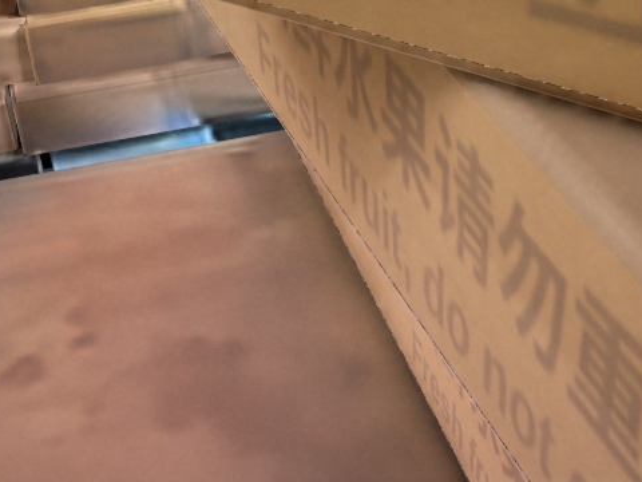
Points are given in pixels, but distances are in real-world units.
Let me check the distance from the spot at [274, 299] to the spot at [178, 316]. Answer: Around 3.7 centimeters.
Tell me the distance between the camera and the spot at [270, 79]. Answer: Around 33.3 centimeters.
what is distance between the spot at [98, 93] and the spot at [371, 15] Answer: Around 125.7 centimeters.
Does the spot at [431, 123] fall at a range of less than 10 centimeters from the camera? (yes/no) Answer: No.
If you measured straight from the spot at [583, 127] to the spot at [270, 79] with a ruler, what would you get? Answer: Around 14.0 centimeters.
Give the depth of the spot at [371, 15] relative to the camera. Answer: Around 21.9 centimeters.
